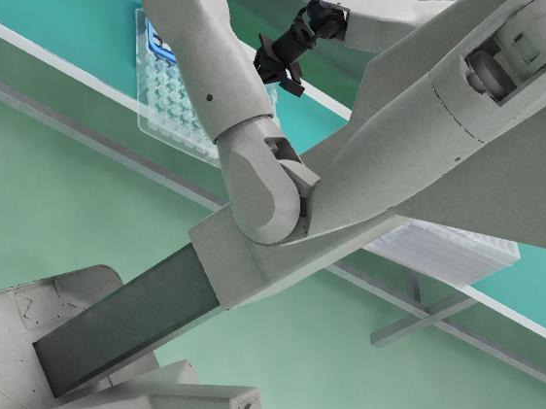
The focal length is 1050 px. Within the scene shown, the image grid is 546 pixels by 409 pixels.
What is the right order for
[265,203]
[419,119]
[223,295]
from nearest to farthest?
[419,119], [265,203], [223,295]

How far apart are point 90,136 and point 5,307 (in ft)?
1.906

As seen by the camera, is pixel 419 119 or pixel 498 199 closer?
pixel 419 119

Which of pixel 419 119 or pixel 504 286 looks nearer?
pixel 419 119

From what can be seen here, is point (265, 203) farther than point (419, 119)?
Yes

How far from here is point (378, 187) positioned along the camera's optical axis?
1341mm

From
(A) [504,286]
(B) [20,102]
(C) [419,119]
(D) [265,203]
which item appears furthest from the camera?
(A) [504,286]

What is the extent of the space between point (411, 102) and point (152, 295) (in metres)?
0.788

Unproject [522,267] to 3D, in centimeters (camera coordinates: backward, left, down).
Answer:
(-280.8, -64.2, 16.1)

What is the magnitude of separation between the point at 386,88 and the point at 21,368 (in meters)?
0.995

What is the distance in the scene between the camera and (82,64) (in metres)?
1.930

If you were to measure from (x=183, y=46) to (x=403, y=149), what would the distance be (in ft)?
1.186

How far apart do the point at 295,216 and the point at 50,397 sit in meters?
0.935

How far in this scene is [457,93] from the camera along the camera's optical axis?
1.273m

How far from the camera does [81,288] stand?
2305mm

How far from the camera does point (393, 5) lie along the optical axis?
199.6cm

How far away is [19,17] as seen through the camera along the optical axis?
186.5cm

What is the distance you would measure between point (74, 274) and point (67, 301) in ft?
0.246

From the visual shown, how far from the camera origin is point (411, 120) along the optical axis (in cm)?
130.3

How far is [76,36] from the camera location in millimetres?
1954

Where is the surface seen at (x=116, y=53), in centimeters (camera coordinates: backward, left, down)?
(-201.5, 30.4, -29.2)

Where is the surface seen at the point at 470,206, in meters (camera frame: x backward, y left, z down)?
(-1.503, -0.274, 0.002)

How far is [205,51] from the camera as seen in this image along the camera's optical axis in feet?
4.767
